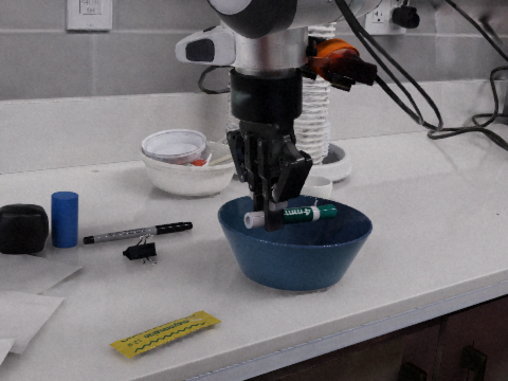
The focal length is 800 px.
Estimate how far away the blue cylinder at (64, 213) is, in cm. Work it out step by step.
Real span ≈ 6.5 cm
Opposite edges: (64, 191), (64, 248)
Apparent span = 248 - 191 = 57 px
Distance from the camera = focal length * real span / apparent span = 800 * 6.5 / 57 = 91.2 cm
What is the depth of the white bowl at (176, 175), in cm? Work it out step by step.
Real span ≈ 12.1 cm
Opposite edges: (146, 168), (230, 180)
Apparent span = sqrt((230 - 146)^2 + (180 - 168)^2) = 85 px
Distance from the camera = focal length * real span / apparent span = 800 * 12.1 / 85 = 113.9 cm
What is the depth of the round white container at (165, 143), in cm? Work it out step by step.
Real span ≈ 9.2 cm
Opposite edges: (141, 143), (205, 143)
Apparent span = 205 - 141 = 64 px
Distance from the camera = focal length * real span / apparent span = 800 * 9.2 / 64 = 115.0 cm
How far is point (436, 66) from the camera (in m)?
1.733
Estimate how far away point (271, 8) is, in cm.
63.8
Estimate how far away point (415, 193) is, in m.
1.286
